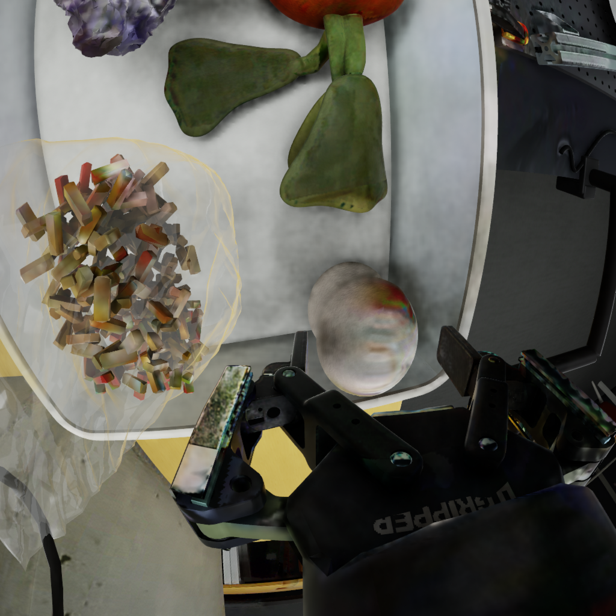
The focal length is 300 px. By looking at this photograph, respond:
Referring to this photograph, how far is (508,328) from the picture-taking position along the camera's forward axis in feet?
5.02

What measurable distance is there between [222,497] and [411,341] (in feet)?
0.41

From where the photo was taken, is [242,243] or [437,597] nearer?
[437,597]

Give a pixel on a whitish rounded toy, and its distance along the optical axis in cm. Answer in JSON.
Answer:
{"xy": [352, 343], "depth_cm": 15.5}

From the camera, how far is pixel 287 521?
0.06 meters

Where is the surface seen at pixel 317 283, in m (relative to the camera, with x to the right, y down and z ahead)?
(0.007, -0.017, 0.205)

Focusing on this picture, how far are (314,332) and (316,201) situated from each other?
3.64 inches

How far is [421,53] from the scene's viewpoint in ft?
0.42

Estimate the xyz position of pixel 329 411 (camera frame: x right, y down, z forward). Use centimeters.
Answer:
(0.6, 3.0, 8.6)

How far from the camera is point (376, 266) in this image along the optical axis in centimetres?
22.9

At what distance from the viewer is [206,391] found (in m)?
0.21

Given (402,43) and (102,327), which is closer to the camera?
(102,327)

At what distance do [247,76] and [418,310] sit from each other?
19.4cm

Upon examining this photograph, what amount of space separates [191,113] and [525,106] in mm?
372

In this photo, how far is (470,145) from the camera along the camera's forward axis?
12.5 cm

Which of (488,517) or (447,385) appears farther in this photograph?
(447,385)

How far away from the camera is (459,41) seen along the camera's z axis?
0.10 meters

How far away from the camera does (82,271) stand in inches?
2.98
